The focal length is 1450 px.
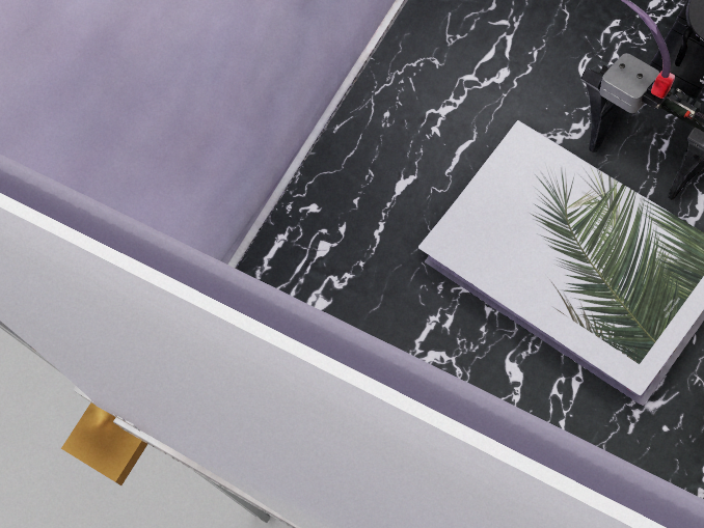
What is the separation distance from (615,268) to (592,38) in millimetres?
283

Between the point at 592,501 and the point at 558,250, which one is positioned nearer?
the point at 592,501

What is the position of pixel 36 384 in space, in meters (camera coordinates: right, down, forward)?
(-0.517, 0.198, 2.385)

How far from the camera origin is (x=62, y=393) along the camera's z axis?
7.779ft

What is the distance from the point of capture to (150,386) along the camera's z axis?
1.098m

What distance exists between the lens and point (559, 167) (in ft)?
4.882

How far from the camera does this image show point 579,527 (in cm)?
55.5

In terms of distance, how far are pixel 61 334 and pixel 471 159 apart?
1.953 ft

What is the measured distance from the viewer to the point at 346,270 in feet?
5.031

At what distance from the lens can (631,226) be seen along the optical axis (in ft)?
4.762

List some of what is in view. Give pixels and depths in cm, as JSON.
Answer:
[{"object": "white palm leaf book", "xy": [530, 223], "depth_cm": 147.3}]

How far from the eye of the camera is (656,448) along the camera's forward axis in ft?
4.630

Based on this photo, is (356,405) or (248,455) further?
(248,455)

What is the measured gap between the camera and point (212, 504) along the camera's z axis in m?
2.262

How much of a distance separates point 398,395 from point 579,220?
38.68 inches

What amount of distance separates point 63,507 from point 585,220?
1170 mm

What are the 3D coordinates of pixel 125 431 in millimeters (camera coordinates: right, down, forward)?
(-244, 180, 1567)

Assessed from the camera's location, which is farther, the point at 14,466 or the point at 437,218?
the point at 14,466
